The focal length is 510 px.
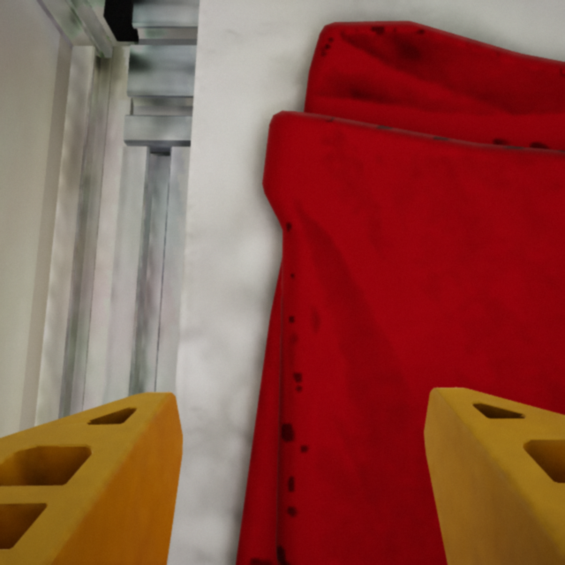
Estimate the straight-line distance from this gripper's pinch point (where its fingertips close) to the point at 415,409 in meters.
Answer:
0.072

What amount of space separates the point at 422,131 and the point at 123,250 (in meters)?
0.116

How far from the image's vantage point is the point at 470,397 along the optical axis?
0.080 metres

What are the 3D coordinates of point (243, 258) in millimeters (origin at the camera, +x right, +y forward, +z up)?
(-13, 172, 8)

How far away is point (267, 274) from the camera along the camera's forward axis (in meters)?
0.171

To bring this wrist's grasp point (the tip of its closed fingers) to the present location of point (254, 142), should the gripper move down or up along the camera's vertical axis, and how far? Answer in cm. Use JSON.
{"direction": "up", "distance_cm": 7.1}

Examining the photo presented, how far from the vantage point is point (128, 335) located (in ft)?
0.617

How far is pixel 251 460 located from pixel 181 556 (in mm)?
36

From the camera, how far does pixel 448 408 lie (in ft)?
0.256

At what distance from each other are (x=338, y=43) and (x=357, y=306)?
9.2 cm

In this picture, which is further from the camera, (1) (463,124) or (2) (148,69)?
(2) (148,69)

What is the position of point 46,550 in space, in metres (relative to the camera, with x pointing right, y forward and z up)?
(-0.022, 0.047, -0.025)

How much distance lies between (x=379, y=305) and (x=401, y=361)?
0.060 ft

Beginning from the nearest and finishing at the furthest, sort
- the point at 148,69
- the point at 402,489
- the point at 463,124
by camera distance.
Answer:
the point at 402,489 < the point at 463,124 < the point at 148,69

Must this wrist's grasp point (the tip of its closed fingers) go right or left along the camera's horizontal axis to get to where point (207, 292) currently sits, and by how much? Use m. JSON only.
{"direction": "left", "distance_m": 0.029}

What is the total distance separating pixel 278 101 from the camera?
0.181 metres

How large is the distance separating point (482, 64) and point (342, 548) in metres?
0.162

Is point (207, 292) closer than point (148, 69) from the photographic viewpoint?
Yes

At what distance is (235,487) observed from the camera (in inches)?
6.31

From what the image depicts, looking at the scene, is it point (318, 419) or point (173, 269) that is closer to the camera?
point (318, 419)

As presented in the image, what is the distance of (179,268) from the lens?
0.628 feet

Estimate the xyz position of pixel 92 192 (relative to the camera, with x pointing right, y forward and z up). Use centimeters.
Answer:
(-8.6, 23.2, 4.0)

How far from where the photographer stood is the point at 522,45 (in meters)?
0.182

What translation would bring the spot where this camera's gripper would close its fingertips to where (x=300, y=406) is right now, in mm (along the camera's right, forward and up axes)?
(2, 61, -16)

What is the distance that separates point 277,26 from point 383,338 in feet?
0.387

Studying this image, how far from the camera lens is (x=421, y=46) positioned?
17.7 cm

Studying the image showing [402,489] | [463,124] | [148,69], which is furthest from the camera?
[148,69]
